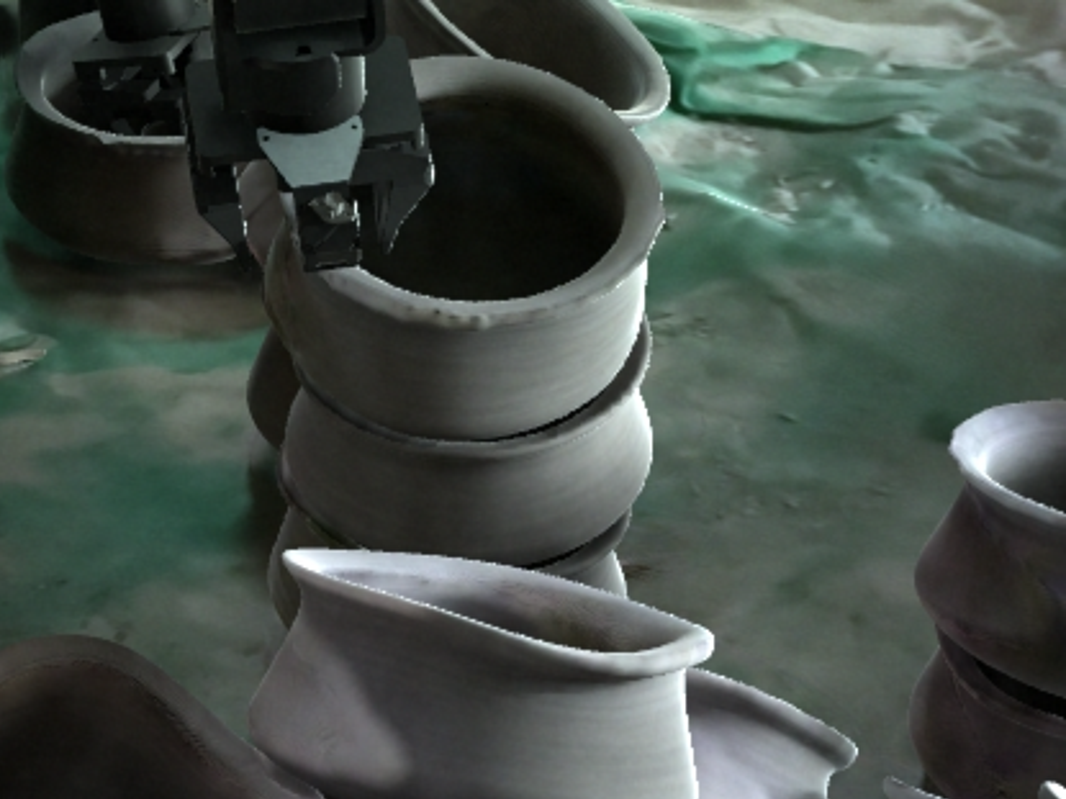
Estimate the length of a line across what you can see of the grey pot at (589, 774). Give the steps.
Actual size ≈ 17.1 cm
Edges: (272, 661), (690, 740)
Size in the image = √((690 - 272)² + (740 - 661)²) = 425 px
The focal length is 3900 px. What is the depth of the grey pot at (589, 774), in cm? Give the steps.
Distance from the camera = focal length × actual size / size in the image = 3900 × 17.1 / 425 = 156.9 cm
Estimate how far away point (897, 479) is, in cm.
215.3
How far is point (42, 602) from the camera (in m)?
2.03
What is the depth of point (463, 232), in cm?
193.4
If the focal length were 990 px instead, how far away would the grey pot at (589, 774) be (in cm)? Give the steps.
Distance from the camera = focal length × actual size / size in the image = 990 × 17.1 / 425 = 39.8 cm
